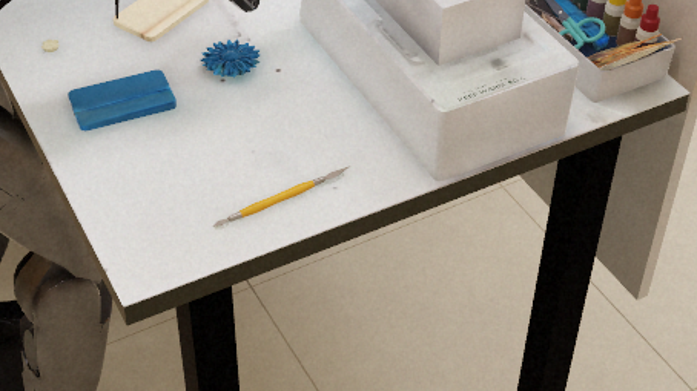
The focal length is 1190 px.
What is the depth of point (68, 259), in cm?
136.4
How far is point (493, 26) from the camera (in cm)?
100.9
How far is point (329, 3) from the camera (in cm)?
110.4
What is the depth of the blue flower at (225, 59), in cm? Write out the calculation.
Actual span ≈ 5.3 cm
Opposite edges: (204, 63), (259, 54)
Span in pixels = √((259 - 204)² + (63 - 54)²) = 56 px
Depth = focal length · actual span / span in pixels = 1190 · 5.3 / 56 = 112.6 cm
